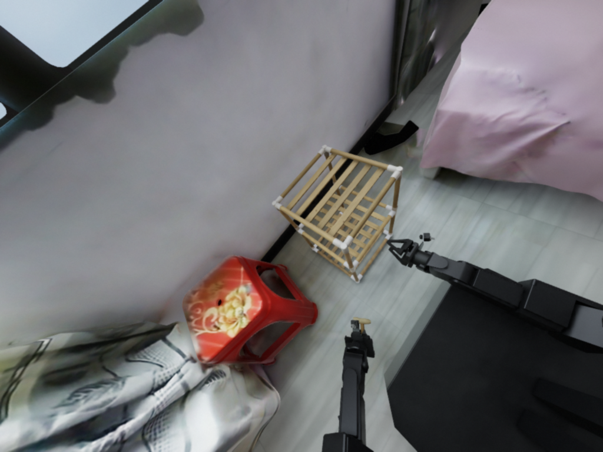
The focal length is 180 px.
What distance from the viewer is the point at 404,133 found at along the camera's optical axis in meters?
1.34

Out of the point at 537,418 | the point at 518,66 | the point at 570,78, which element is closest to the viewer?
the point at 537,418

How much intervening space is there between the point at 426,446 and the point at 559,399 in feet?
1.14

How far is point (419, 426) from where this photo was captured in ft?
1.78

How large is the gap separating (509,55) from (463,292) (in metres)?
0.83

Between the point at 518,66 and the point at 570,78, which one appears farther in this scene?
the point at 518,66

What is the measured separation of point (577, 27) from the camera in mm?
549

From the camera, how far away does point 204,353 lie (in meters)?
0.64

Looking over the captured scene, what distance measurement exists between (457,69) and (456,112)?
0.16 metres

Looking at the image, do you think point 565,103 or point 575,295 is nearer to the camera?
point 575,295

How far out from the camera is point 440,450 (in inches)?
20.14

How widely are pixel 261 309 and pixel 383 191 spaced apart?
56.9 centimetres

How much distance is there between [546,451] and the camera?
1.502 ft

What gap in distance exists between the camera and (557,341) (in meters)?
0.53

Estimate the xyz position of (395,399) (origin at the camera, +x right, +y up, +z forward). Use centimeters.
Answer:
(29.9, -55.2, 58.5)

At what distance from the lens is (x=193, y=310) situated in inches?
28.83

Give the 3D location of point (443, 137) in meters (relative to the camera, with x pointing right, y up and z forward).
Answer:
(0.680, 0.424, 0.880)
